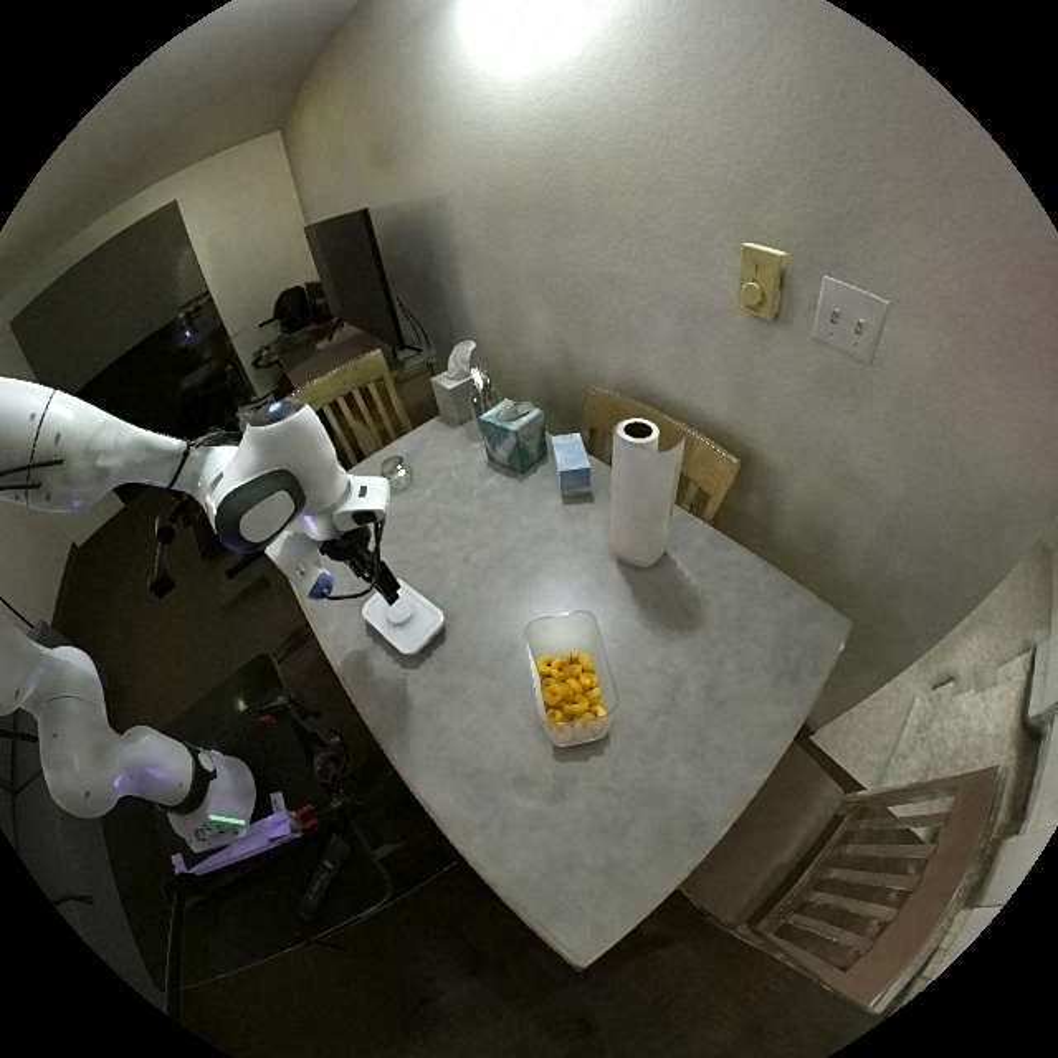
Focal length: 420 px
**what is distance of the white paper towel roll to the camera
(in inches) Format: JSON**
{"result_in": 24.9}

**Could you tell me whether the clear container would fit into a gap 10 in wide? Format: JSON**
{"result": true}

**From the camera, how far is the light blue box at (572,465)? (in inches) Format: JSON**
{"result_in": 34.5}

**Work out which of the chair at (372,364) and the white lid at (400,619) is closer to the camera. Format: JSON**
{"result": "white lid"}

